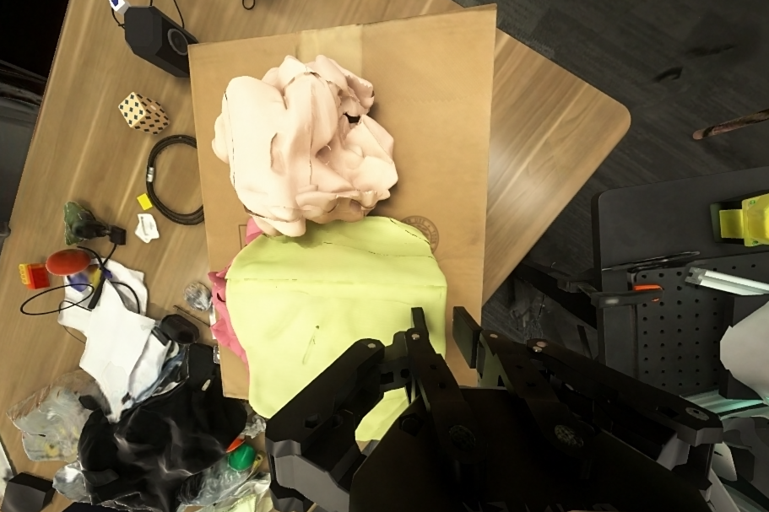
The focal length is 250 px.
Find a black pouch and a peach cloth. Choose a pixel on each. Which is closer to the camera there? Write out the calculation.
Black pouch: at (171, 327), depth ≈ 65.0 cm
Peach cloth: at (318, 153), depth ≈ 23.6 cm
Compare the depths: 23.6 < 65.0
Answer: peach cloth
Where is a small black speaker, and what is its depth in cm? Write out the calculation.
Position in the image: (161, 35)
Edge pixels: (137, 55), (161, 11)
Size in the image = √((161 − 137)² + (55 − 11)²) = 50 px
Physical size ≈ 9.7 cm
Depth = focal length × physical size / size in the image = 250 × 9.7 / 50 = 48.5 cm
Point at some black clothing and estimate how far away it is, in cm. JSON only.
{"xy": [188, 418], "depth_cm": 62.0}
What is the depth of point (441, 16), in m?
0.249
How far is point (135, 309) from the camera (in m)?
0.700
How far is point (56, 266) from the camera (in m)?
0.641
